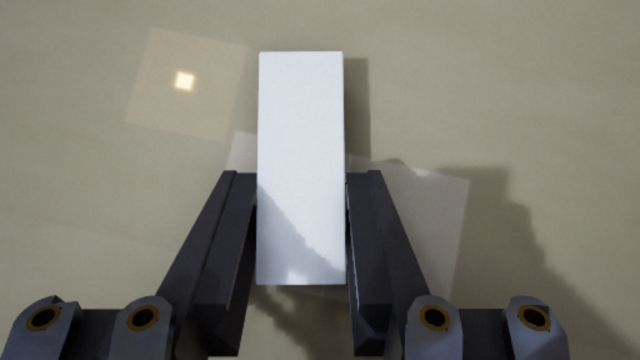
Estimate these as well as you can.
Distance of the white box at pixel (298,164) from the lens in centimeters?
12.4 cm
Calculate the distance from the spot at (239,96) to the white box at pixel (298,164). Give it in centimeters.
5.3 cm
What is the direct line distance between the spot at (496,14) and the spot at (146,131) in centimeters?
15.9 cm
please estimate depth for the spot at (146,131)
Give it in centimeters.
15.6 cm
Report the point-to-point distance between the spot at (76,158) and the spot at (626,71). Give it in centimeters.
23.6 cm
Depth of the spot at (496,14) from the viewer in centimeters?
16.1 cm
